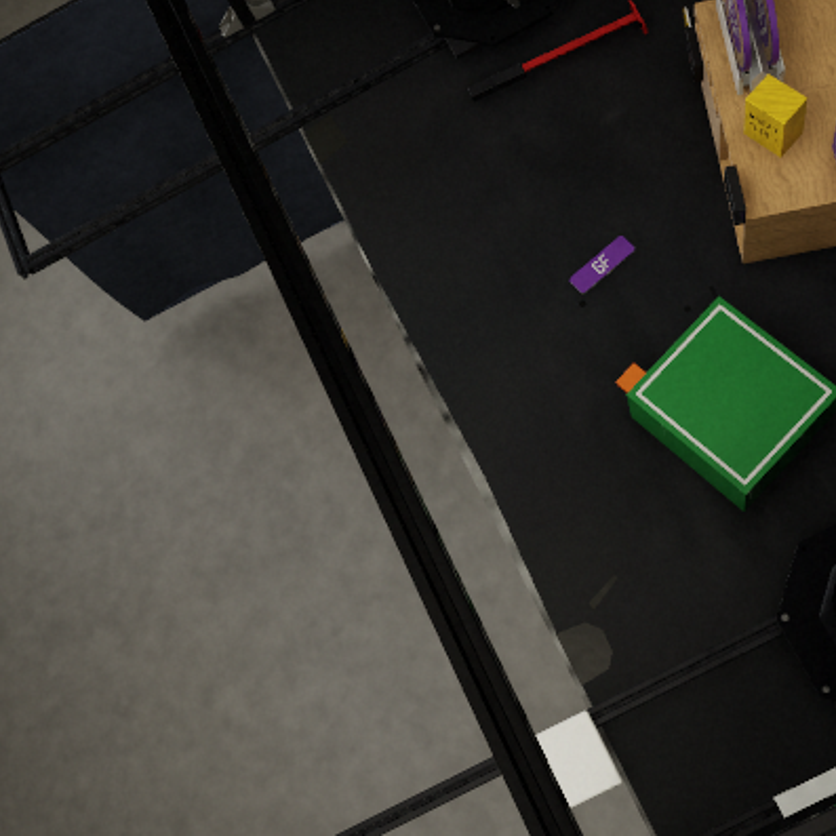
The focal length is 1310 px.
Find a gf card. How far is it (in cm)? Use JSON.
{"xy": [624, 251], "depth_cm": 156.8}
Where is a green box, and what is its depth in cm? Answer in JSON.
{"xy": [738, 380], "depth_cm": 139.8}
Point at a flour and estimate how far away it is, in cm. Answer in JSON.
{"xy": [767, 125], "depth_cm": 138.7}
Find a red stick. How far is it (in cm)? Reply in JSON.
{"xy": [487, 89], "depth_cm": 167.4}
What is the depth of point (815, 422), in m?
1.378
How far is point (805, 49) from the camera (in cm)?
146.3
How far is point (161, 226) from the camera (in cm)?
225.0
